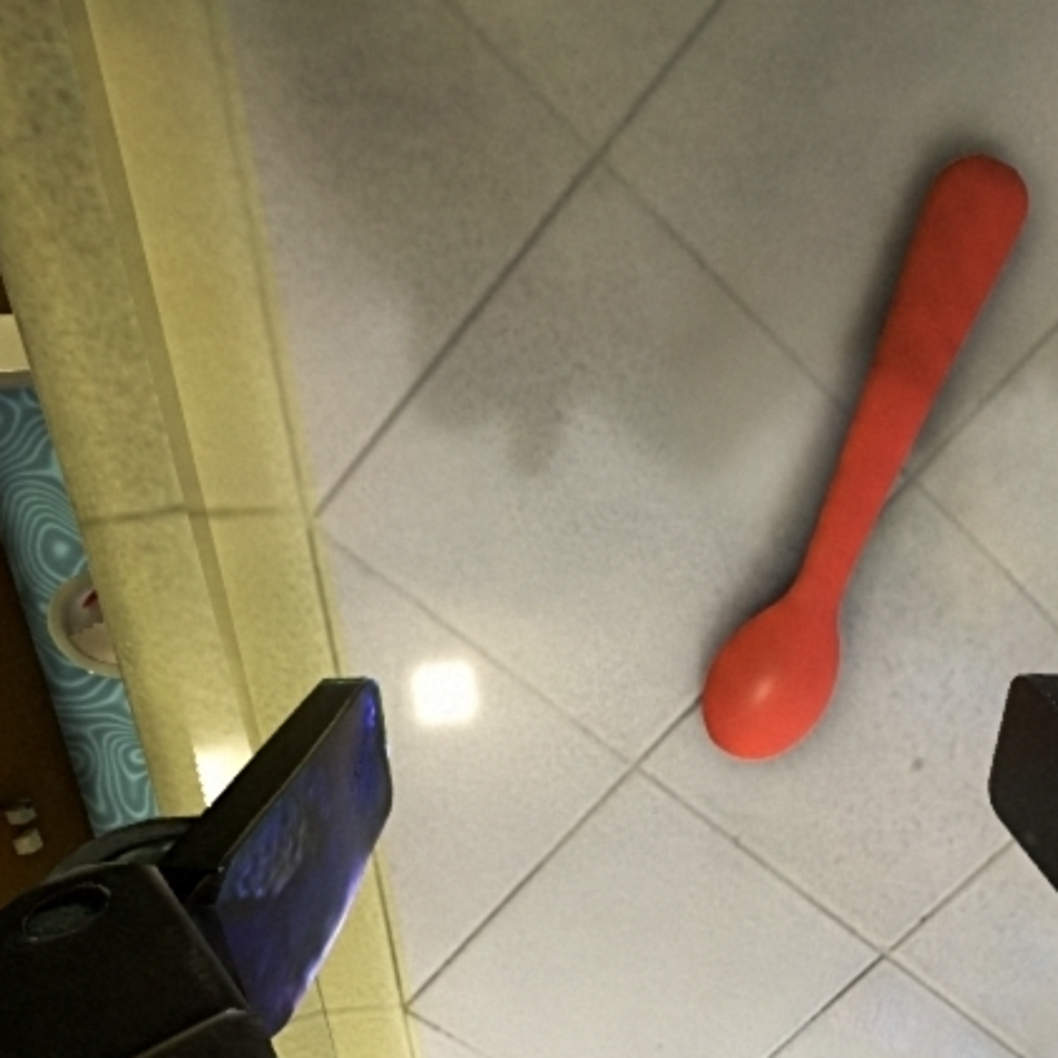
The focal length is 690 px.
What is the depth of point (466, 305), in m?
0.16
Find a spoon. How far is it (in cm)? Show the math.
Pixel: (780, 662)
Endpoints: (736, 757), (1007, 166)
Span in the image = √((1007 − 736)² + (757 − 166)²) = 650 px
Physical span ≈ 15.5 cm
Depth = focal length × physical span / span in the image = 690 × 15.5 / 650 = 16.5 cm
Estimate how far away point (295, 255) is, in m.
0.15
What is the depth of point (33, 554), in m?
0.36
